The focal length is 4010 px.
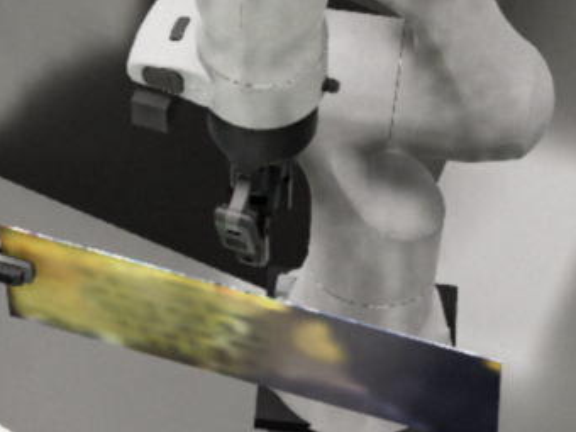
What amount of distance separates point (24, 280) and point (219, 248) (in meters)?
1.365

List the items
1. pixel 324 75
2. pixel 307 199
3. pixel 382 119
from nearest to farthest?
pixel 324 75 → pixel 382 119 → pixel 307 199

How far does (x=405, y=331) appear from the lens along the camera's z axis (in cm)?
338.9

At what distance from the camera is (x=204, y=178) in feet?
13.851

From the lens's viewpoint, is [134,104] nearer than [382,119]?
Yes

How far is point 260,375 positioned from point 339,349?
9.0 centimetres

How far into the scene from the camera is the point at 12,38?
4.246m

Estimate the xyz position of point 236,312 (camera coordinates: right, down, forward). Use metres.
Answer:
(-0.037, 0.069, 2.859)

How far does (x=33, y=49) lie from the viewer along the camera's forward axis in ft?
13.914

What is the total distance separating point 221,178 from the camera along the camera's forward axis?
165.74 inches

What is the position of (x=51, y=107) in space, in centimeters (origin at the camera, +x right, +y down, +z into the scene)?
(-25.2, -11.6, 427.4)

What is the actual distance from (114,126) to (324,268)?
921 millimetres

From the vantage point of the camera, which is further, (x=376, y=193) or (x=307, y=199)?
(x=307, y=199)

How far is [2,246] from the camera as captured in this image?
289.0 centimetres

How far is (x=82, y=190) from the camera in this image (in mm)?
4320

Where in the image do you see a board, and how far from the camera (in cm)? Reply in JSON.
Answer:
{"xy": [209, 322], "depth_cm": 288.3}

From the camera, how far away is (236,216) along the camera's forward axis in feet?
8.887

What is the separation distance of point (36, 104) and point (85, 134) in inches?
2.49
